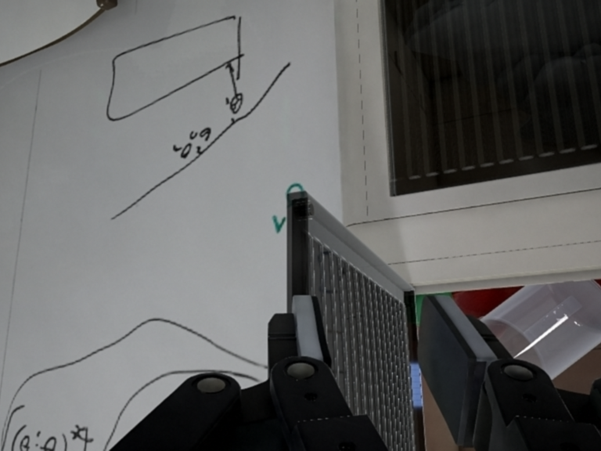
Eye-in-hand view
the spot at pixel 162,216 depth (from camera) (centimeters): 89
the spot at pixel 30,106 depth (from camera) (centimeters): 109
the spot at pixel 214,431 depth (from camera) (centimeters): 11
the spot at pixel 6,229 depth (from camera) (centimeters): 103
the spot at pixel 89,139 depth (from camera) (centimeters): 100
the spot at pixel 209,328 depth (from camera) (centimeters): 81
